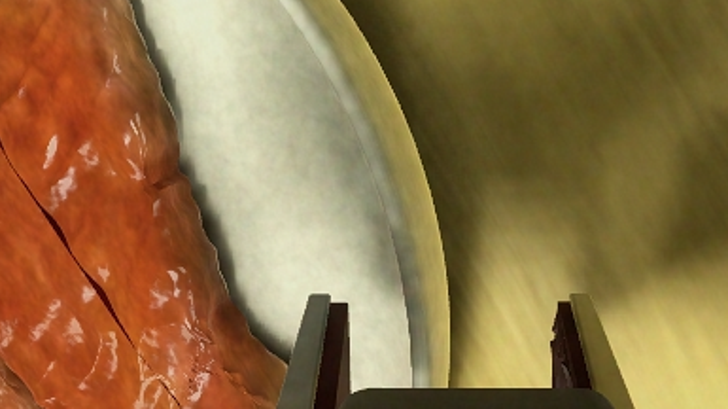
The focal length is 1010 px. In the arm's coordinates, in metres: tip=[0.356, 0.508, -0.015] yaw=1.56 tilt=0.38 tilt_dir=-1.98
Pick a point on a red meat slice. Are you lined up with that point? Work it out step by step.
Red meat slice: at (16, 203)
Where the gripper would land: (499, 284)
Gap right in the picture ≈ -0.098 m
Gap up in the picture ≈ 0.012 m
Picture right, in the arm's axes = (cos(yaw), sin(yaw)) = (cos(1.56), sin(1.56)) = (0.011, 1.000)
Picture up, in the arm's axes = (-sin(yaw), cos(yaw)) = (-1.000, 0.011)
Move = gap right × picture right + gap up × picture up = -0.098 × (0.011, 1.000) + 0.012 × (-1.000, 0.011) = (-0.013, -0.098) m
New position = tip + move = (0.356, 0.508) + (-0.013, -0.098) = (0.343, 0.410) m
Distance to move = √((-0.013)² + (-0.098)²) = 0.099 m
Lined up (within 0.02 m)? 0.099 ≥ 0.02, so no
